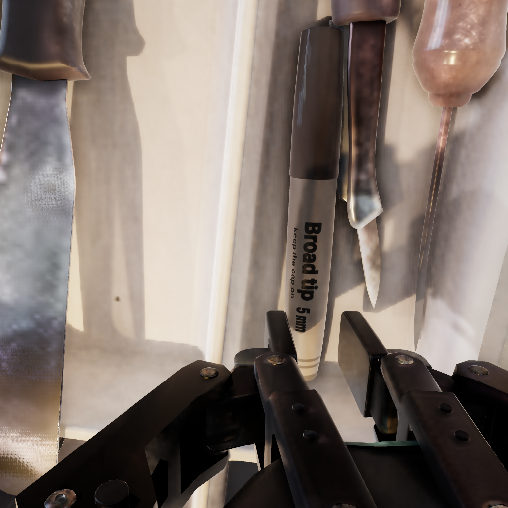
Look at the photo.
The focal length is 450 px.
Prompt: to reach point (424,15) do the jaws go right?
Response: yes

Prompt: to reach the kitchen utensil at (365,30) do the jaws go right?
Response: yes

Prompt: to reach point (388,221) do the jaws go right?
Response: yes

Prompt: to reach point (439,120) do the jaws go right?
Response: yes

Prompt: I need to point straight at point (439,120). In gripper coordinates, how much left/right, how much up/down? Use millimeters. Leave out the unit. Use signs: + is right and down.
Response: (52, -79)

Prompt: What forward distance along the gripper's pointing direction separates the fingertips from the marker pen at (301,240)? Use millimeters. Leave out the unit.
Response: 12

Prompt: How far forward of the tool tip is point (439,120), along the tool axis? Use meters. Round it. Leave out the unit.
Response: 0.02

